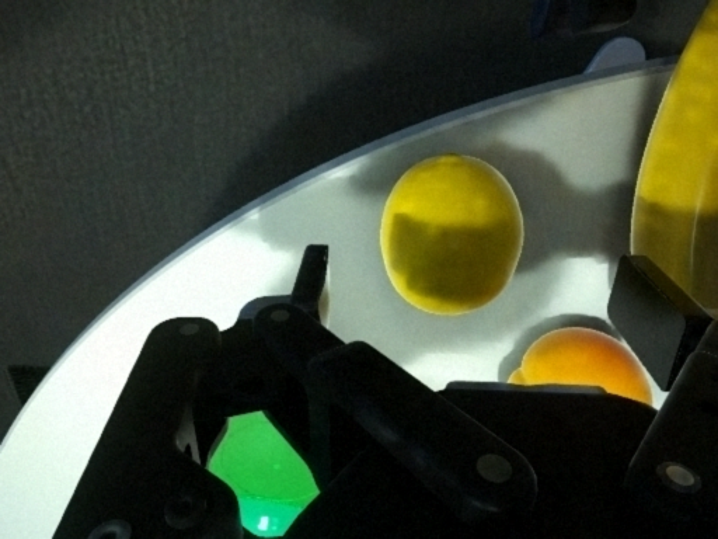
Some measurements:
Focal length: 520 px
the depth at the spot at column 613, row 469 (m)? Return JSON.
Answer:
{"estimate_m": 0.080}
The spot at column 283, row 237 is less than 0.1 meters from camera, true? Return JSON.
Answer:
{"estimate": false}
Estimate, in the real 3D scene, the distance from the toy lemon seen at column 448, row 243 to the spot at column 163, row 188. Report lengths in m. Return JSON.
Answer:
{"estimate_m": 0.938}
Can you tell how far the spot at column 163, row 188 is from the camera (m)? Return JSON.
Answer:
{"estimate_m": 1.005}
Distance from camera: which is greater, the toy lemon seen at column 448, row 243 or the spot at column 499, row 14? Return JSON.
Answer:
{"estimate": "spot at column 499, row 14"}
